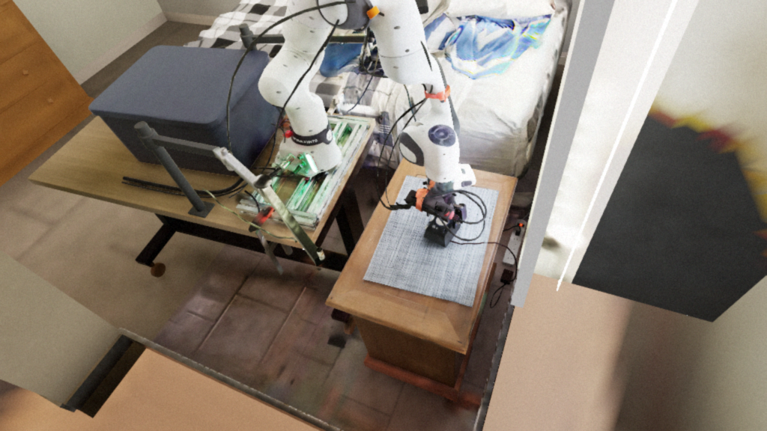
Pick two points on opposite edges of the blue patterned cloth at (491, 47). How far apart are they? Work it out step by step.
True span ≈ 40.2 cm
Edge pixels: (450, 51), (540, 43)
Span in pixels = √((540 - 450)² + (51 - 43)²) = 90 px
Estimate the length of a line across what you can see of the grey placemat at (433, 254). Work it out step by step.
True span ≈ 33.1 cm
Edge pixels: (379, 240), (481, 267)
Span in pixels = √((481 - 379)² + (267 - 240)²) = 106 px
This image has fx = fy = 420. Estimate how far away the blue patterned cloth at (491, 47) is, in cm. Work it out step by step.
Depth = focal length × true span / span in pixels = 420 × 40.2 / 90 = 187.6 cm
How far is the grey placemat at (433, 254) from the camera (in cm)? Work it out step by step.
Depth = focal length × true span / span in pixels = 420 × 33.1 / 106 = 131.2 cm
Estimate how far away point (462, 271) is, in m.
1.244
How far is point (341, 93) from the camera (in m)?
1.825
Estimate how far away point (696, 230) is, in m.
0.782
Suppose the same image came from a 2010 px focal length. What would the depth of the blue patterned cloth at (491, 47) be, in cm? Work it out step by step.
Depth = focal length × true span / span in pixels = 2010 × 40.2 / 90 = 897.8 cm
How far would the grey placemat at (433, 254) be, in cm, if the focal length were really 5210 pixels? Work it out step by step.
Depth = focal length × true span / span in pixels = 5210 × 33.1 / 106 = 1626.9 cm
